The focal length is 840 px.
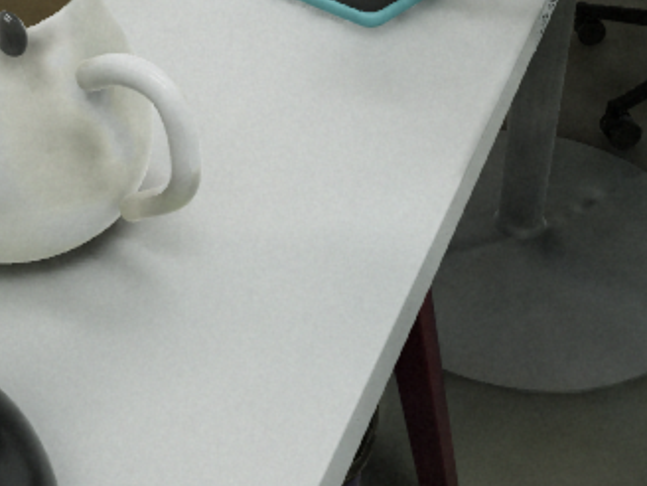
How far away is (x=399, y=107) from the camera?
41.0cm

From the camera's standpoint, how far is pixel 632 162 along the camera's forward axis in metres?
1.543

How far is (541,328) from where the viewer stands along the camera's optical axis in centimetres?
123.3

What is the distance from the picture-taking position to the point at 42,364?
0.302 m

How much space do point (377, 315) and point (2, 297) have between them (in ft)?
0.476

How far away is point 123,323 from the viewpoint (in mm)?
315

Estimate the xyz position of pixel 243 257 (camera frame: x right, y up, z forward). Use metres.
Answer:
(-0.032, -0.005, 0.338)

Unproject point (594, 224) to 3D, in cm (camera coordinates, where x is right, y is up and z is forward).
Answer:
(43.8, 3.3, 137.1)

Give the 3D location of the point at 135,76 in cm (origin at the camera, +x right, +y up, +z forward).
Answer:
(-6.3, 5.5, 27.3)

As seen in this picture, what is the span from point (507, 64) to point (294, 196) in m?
0.150

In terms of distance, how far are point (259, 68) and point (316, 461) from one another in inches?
9.39

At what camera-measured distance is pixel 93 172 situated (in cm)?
30.5

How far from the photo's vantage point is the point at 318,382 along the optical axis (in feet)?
0.958

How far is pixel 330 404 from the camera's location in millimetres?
285

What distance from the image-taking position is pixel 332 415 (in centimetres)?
28.2
